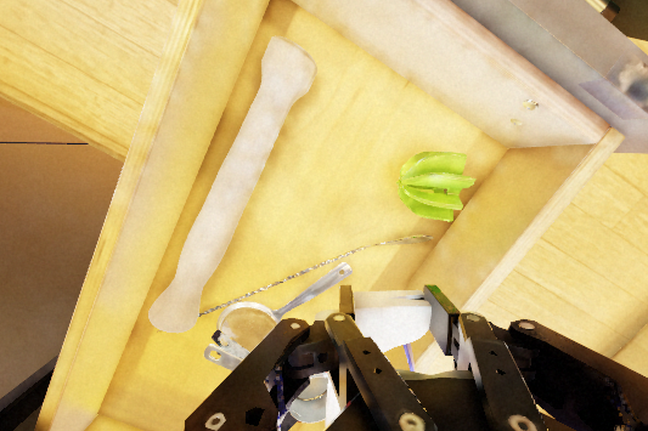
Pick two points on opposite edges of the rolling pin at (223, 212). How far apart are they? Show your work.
True size ≈ 27.3 cm
Opposite edges: (170, 332), (298, 44)
Size in pixels = √((298 - 170)² + (332 - 44)²) = 315 px
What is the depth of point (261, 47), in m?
0.229
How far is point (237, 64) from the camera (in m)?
0.224
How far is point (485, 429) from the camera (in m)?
0.070
